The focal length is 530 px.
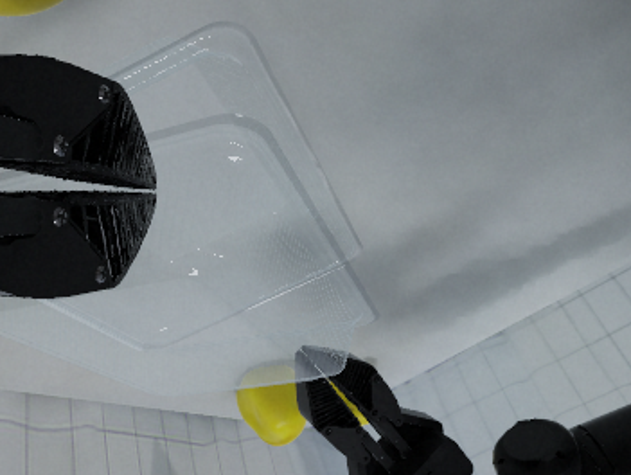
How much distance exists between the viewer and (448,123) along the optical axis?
389mm

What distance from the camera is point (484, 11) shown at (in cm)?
32.1

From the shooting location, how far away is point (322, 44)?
1.002ft

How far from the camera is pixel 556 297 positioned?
746 mm

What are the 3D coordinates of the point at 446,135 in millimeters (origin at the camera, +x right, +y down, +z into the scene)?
(100, -75, 400)

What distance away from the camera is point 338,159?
38.4cm

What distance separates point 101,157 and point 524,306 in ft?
2.287

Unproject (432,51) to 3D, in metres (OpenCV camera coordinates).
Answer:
(0.074, -0.114, 0.333)

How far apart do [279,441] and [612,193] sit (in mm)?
447

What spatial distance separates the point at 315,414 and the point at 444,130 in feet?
0.735

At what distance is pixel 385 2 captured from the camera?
11.68 inches

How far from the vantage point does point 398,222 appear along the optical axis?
1.548ft

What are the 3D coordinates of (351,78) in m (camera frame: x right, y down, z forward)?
(0.023, -0.097, 0.330)

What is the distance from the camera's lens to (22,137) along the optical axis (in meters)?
0.115

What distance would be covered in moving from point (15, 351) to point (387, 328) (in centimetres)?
39.8

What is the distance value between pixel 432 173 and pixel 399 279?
0.161m

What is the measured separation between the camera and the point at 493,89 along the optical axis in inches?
14.79
